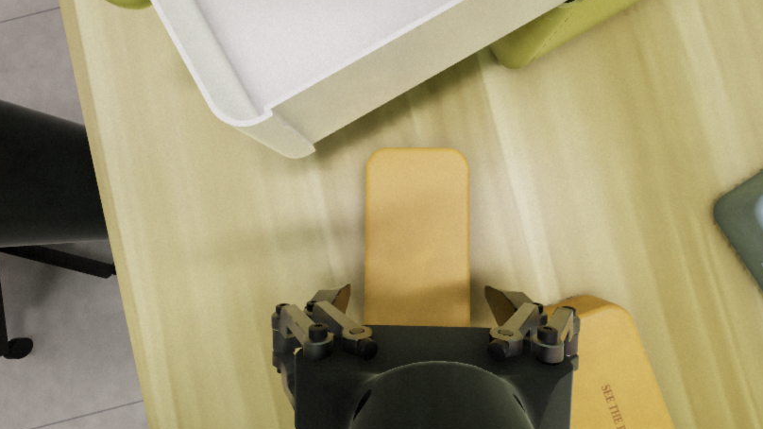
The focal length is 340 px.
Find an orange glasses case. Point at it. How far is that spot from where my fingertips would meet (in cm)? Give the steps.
Where the fingertips would meet: at (417, 287), depth ≈ 22.9 cm
Orange glasses case: at (432, 286), depth ≈ 21.0 cm
Forward = object depth - fingertip depth = 21.0 - 22.9 = -1.9 cm
Right of the fingertips ≈ 0.8 cm
Down from the fingertips ≈ -0.4 cm
Distance = √(forward² + right² + down²) = √((-1.9)² + 0.8² + (-0.4)²) = 2.1 cm
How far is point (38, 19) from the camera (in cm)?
102.0
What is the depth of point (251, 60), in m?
0.175
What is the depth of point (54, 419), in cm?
96.4
